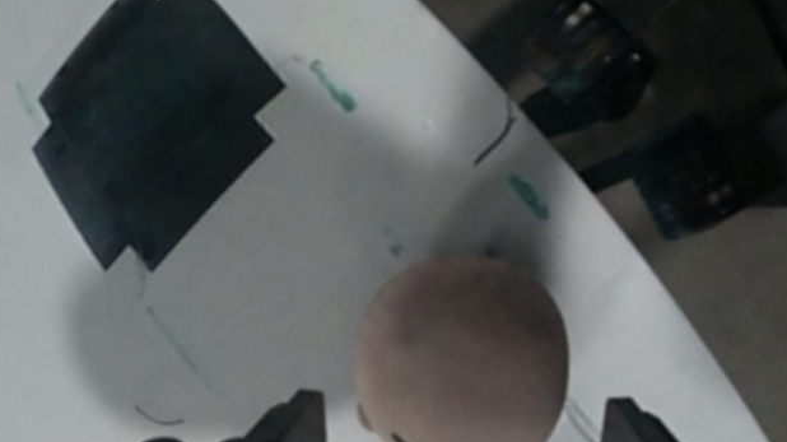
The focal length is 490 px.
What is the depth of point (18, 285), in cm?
24.3
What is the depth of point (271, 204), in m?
0.237
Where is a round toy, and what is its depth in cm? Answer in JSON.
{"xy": [496, 354], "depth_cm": 16.1}
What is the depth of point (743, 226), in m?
0.969
